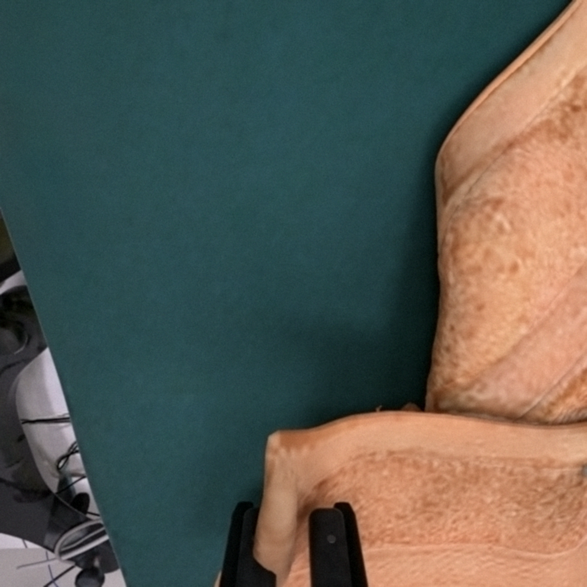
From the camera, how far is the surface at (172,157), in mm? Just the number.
145
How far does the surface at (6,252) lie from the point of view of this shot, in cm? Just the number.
65
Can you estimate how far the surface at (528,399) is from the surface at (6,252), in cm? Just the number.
74
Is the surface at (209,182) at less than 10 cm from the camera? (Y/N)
N
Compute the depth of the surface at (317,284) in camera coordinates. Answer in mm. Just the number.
166
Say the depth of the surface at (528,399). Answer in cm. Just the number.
14
